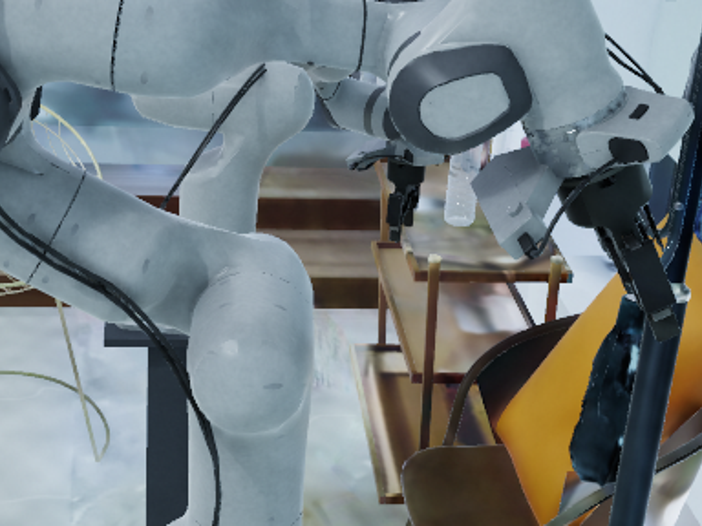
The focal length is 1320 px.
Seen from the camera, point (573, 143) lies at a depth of 1.04m.
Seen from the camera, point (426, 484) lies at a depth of 2.31m.
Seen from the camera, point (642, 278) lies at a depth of 1.06m.
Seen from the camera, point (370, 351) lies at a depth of 3.23m.
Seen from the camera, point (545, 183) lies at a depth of 1.06m.
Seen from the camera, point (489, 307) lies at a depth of 2.87m.
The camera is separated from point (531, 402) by 2.35m.
